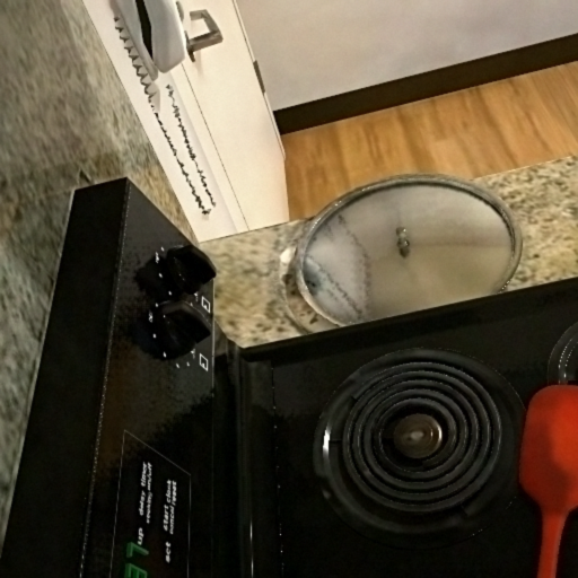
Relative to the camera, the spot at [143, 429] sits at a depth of 56.8 cm.
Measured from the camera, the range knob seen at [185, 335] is 64.9 cm away.
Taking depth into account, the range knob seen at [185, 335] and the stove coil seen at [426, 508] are 27.9 cm apart.
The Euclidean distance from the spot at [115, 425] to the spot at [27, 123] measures 27.9 cm.
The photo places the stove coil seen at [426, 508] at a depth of 71.3 cm.
